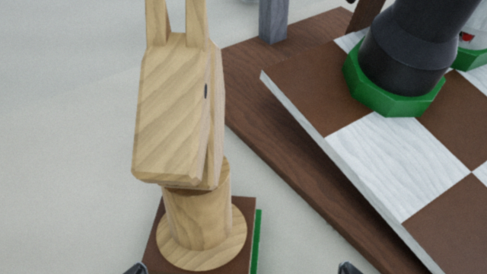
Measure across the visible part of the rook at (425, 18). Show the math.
Actual size ≈ 3.0 cm
Edges: (394, 1), (458, 36)
Size in pixels = √((458 - 394)² + (36 - 1)²) = 73 px
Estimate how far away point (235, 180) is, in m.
0.218
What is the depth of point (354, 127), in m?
0.191
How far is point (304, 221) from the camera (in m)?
0.199
